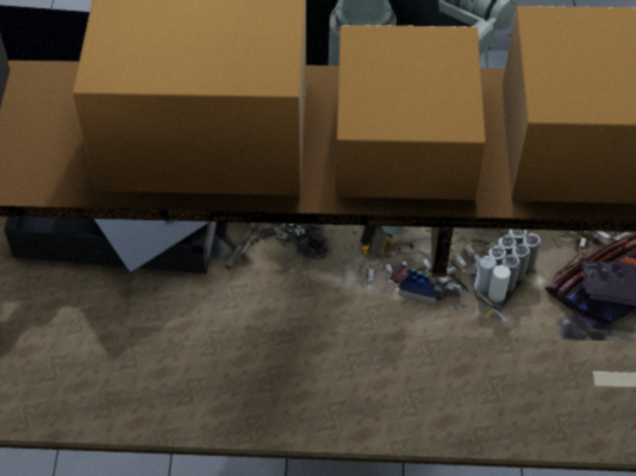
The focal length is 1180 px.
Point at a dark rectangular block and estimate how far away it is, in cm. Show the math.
Position in the image: (621, 287)
Edges: (607, 301), (609, 261)
Span in the image = √((609 − 607)² + (301 − 261)²) = 40 px
Actual span ≈ 8.5 cm
Depth = focal length × actual span / span in the image = 1180 × 8.5 / 40 = 250.8 cm
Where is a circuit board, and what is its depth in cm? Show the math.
Position in the image: (424, 289)
Edges: (390, 277), (434, 288)
Span in the image = √((434 − 390)² + (288 − 277)²) = 45 px
Actual span ≈ 9.4 cm
Depth = focal length × actual span / span in the image = 1180 × 9.4 / 45 = 246.5 cm
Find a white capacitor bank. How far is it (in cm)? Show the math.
Position in the image: (510, 269)
Edges: (479, 299), (529, 233)
Span in the image = √((529 − 479)² + (299 − 233)²) = 83 px
Actual span ≈ 17.3 cm
Depth = focal length × actual span / span in the image = 1180 × 17.3 / 83 = 246.0 cm
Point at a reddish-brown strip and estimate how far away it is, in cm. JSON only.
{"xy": [565, 293], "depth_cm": 246.3}
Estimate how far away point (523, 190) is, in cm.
165.5
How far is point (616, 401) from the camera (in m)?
2.327
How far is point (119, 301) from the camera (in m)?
2.513
